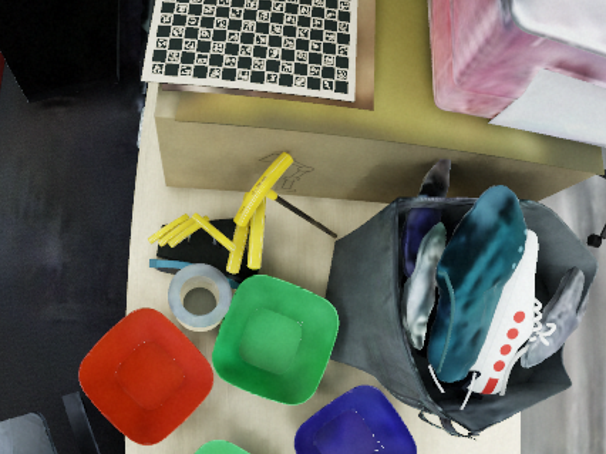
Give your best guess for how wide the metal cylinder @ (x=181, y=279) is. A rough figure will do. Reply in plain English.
Around 0.10 m, I'd say.
